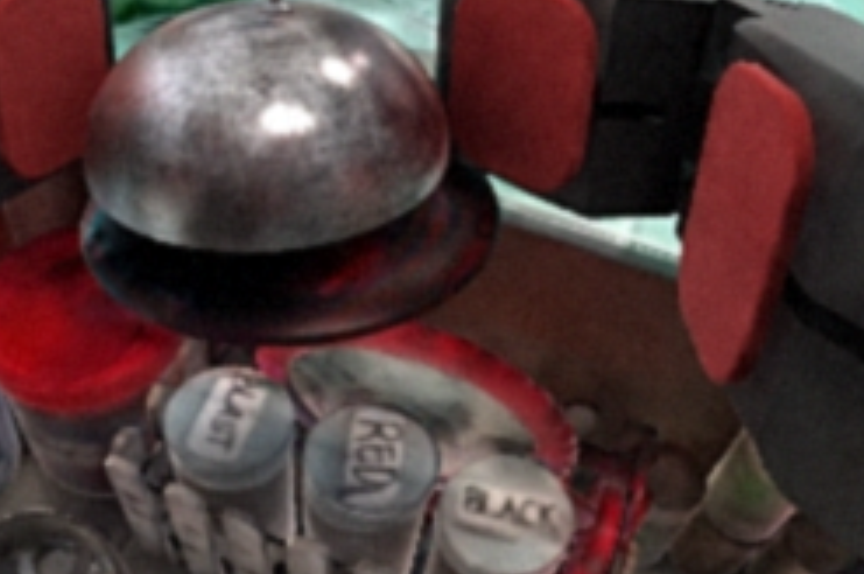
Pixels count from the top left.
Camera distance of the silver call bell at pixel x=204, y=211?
Its depth is about 0.110 meters.
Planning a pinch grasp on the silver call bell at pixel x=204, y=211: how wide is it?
0.063 meters or so.
